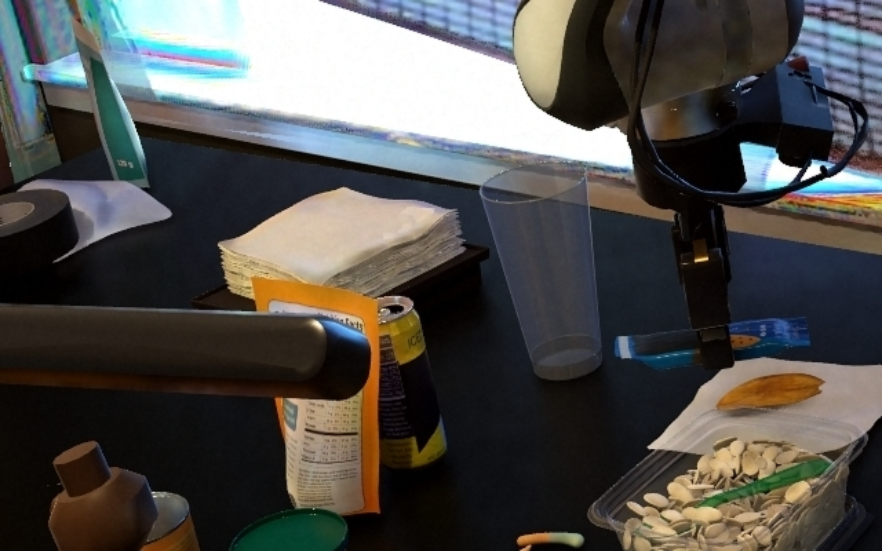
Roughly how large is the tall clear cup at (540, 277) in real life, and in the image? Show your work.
True size: about 19.0 cm
Edge pixels: (531, 164), (550, 380)
Size in pixels = sqrt((550 - 531)^2 + (380 - 164)^2) = 217 px
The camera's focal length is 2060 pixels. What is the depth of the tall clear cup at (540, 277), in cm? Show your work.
Distance = focal length * true size / size in pixels = 2060 * 19.0 / 217 = 180.4 cm
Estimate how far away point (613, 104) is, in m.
1.258
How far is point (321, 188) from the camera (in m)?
2.419
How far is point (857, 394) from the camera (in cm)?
166.2
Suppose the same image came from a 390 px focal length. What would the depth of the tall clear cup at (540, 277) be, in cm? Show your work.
Distance = focal length * true size / size in pixels = 390 * 19.0 / 217 = 34.1 cm
